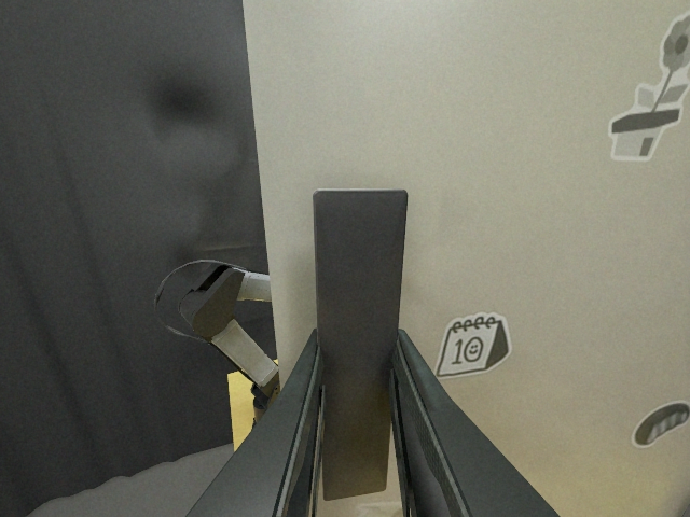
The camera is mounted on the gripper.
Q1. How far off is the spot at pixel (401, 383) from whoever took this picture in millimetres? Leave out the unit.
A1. 82

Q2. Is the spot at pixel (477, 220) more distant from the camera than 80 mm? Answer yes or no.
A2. Yes

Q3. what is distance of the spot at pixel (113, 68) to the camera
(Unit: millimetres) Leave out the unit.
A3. 842

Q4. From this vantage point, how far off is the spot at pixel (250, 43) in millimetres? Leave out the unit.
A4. 89

